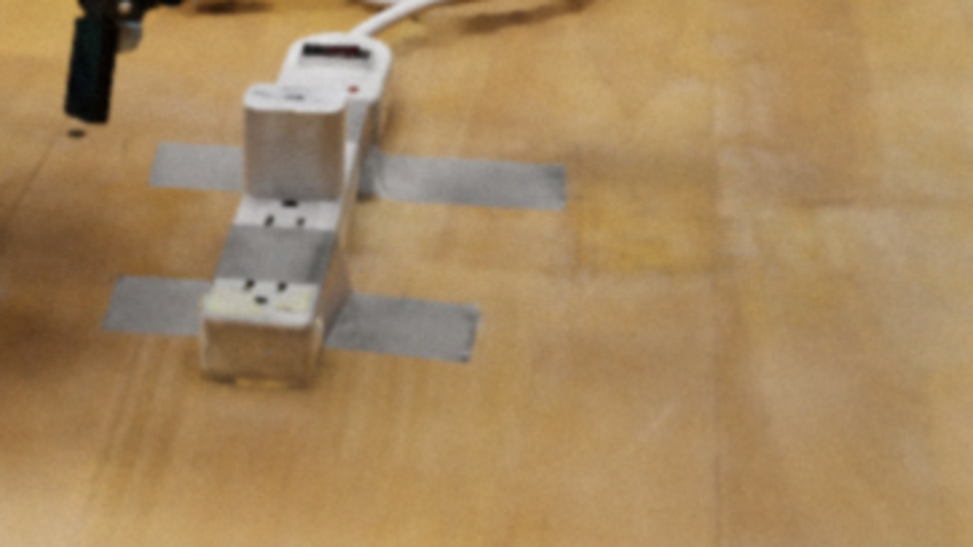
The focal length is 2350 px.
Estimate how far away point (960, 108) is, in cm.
113.7
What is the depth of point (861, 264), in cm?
99.3
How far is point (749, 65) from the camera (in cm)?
118.4
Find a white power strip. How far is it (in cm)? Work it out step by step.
Position in the image: (234, 312)
Edges: (201, 326), (321, 334)
Size in the image = sqrt((321 - 201)^2 + (334 - 326)^2) = 120 px
True size: about 4.6 cm
Distance from the camera = focal length * true size / size in the image = 2350 * 4.6 / 120 = 90.1 cm
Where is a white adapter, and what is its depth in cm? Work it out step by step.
Position in the image: (312, 162)
Edges: (294, 85), (294, 201)
Size in the image = 201 - 85 = 116 px
True size: about 4.8 cm
Distance from the camera = focal length * true size / size in the image = 2350 * 4.8 / 116 = 97.2 cm
